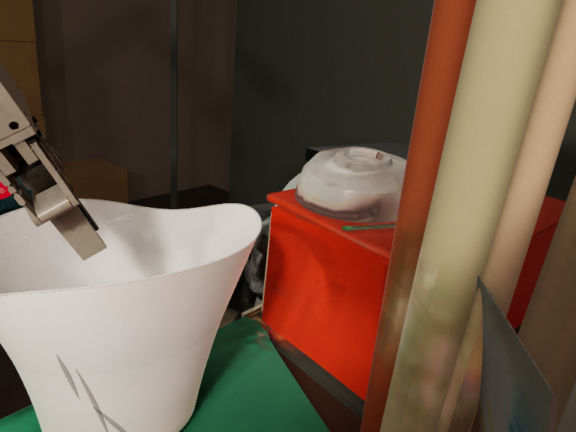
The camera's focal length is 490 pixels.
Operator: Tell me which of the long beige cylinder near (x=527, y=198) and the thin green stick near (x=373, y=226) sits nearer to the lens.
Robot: the long beige cylinder
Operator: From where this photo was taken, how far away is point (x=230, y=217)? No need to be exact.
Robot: 22 inches
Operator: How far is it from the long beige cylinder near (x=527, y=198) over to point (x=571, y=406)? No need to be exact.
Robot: 6 inches
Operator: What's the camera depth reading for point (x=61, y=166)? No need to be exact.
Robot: 15 inches
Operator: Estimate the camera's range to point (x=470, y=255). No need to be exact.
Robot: 15 inches
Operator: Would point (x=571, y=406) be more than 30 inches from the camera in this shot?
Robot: no
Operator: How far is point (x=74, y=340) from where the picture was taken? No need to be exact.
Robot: 15 inches
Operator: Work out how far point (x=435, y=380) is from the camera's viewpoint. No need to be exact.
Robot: 17 inches
